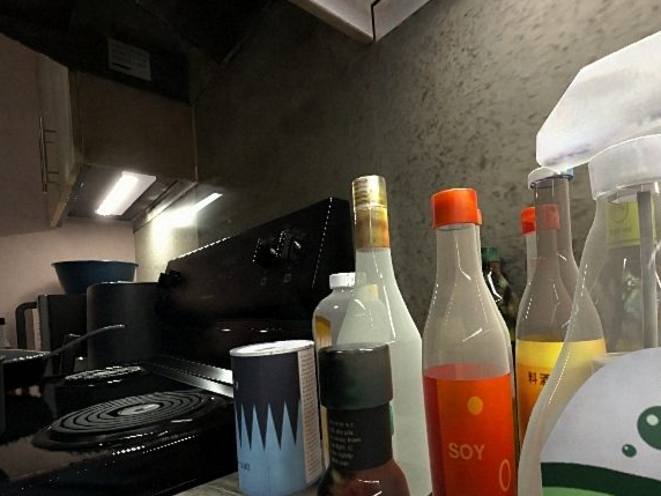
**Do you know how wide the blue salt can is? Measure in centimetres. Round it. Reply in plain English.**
Maybe 8 cm.

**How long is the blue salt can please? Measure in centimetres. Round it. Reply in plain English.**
Roughly 15 cm at its longest.

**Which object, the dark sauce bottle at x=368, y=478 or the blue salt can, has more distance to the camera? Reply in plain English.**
The farther one is the blue salt can.

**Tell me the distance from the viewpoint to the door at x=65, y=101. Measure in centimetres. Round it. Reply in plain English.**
Somewhere near 99 cm.

